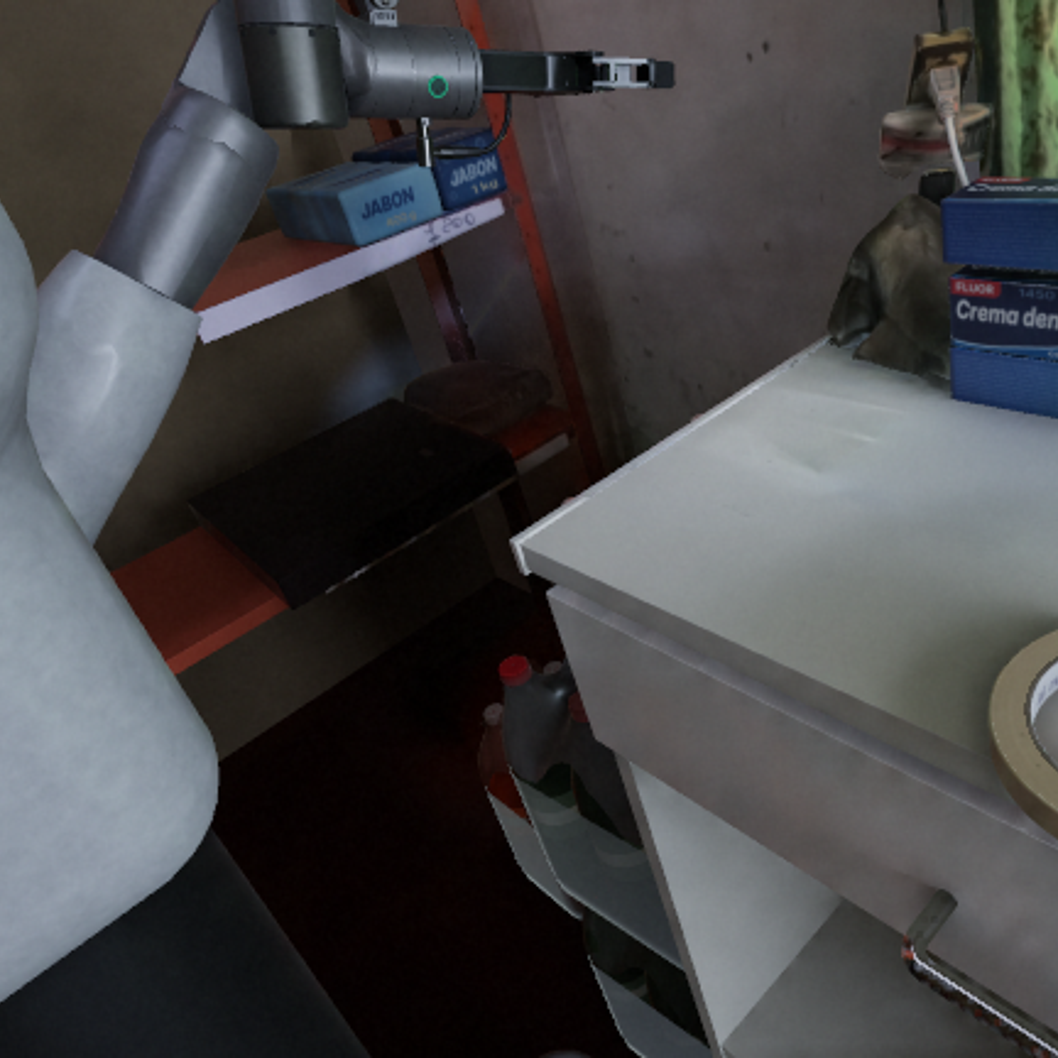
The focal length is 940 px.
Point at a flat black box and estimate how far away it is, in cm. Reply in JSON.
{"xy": [287, 532], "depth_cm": 118.6}
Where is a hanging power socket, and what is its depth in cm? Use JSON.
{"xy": [924, 128], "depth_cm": 77.9}
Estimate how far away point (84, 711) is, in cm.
25.9
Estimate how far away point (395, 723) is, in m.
1.837
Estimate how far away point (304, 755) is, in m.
1.811
